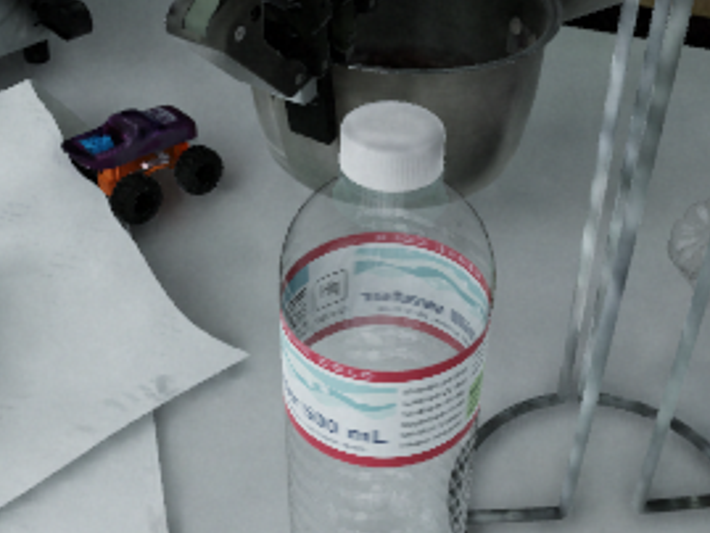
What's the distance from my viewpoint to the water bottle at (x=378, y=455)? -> ~29.3 cm.
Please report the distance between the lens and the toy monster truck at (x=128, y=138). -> ~53.4 cm.
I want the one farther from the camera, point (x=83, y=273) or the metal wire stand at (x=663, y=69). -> Point (x=83, y=273).
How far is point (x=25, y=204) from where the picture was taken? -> ~52.8 cm.
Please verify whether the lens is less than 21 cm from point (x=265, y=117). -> No.
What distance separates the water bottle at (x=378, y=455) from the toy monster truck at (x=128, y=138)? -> ~29.7 cm.
